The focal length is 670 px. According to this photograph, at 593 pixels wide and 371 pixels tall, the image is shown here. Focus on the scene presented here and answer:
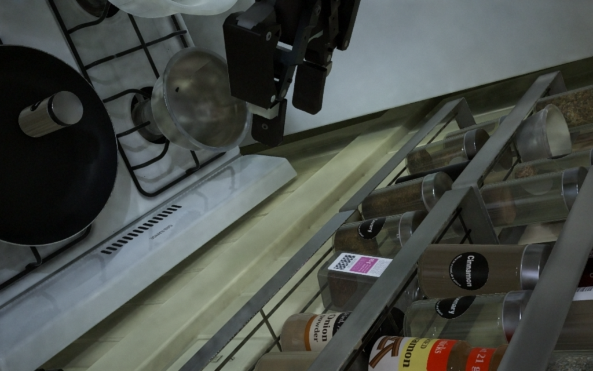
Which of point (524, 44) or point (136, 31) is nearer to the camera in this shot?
point (524, 44)

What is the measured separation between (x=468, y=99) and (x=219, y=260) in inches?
22.80

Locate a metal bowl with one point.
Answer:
[197,129]

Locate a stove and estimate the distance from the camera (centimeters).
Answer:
[82,68], 103.9 centimeters

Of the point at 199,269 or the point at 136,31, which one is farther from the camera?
the point at 136,31

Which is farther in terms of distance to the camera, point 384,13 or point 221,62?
point 221,62

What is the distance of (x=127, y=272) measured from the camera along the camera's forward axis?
0.927 meters

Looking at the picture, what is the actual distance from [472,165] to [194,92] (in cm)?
64.7

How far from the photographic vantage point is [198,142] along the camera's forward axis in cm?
104.1

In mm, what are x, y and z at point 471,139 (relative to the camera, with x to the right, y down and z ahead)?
(189, -49, 726)

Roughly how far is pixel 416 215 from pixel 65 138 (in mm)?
577

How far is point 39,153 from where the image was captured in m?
0.931

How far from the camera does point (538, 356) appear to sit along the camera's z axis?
337 mm

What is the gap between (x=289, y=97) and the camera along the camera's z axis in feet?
4.024

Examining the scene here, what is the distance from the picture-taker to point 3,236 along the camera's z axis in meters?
0.858

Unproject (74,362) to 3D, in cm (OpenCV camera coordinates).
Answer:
(-28.6, 22.8, 86.9)

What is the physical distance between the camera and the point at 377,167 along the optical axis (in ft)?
3.550

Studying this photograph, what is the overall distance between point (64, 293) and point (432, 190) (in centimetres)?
52.4

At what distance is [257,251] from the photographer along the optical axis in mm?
893
